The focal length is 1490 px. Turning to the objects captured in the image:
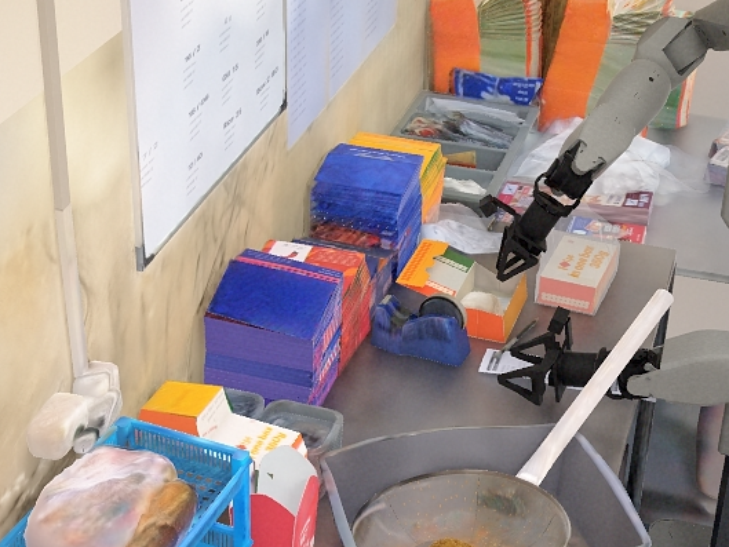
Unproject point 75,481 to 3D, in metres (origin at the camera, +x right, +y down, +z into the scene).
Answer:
(-0.347, 0.249, 1.780)

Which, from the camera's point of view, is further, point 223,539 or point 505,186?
point 505,186

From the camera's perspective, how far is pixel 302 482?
2.07 metres

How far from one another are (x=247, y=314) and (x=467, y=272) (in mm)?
561

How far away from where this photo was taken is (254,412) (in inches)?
88.93

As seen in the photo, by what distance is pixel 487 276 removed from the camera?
2.76 meters

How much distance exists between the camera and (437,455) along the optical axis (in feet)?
7.11

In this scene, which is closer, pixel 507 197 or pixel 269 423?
pixel 269 423

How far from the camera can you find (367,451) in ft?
6.96

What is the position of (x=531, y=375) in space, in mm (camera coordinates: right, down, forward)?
(264, 162, 2362)

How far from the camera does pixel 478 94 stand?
3.46 metres

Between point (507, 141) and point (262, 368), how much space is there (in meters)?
1.17

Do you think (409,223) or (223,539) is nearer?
(223,539)

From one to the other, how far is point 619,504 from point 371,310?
0.76m

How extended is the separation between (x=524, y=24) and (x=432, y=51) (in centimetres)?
22.8

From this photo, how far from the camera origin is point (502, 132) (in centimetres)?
331.3

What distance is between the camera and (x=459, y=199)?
9.984 ft
